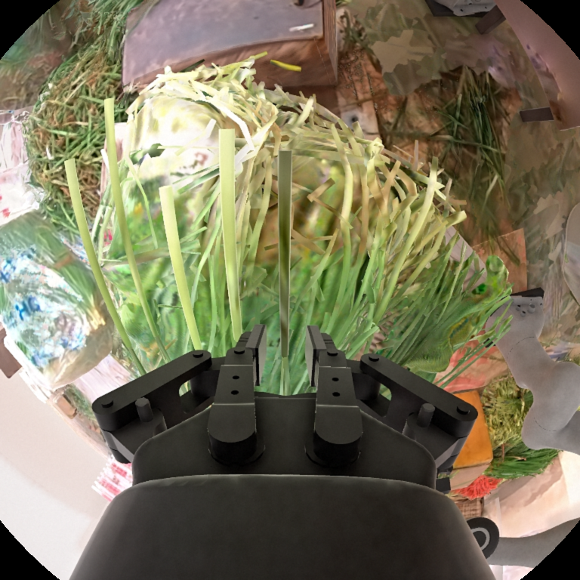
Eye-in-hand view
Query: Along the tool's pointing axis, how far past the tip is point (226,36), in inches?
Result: 6.4 in.
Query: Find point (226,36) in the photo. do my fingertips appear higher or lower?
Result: Lower.
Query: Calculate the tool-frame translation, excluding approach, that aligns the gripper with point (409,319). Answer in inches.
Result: Right by 5.6 in; down by 1.1 in.
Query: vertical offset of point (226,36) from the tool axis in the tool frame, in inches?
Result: Up by 14.6 in.
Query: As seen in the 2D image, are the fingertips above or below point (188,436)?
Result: Above.
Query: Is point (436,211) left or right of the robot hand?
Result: Right.
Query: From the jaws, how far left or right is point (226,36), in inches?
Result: Left by 3.4 in.
